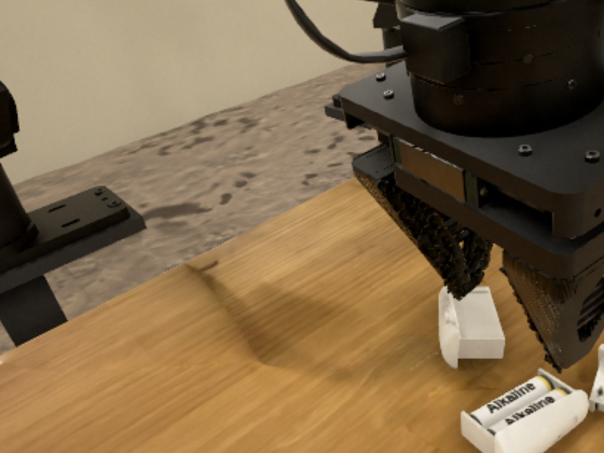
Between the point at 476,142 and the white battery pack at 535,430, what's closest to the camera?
The point at 476,142

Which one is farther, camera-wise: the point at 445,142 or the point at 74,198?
The point at 74,198

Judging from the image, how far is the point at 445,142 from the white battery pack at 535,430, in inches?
5.6 inches

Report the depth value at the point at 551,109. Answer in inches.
5.7 inches

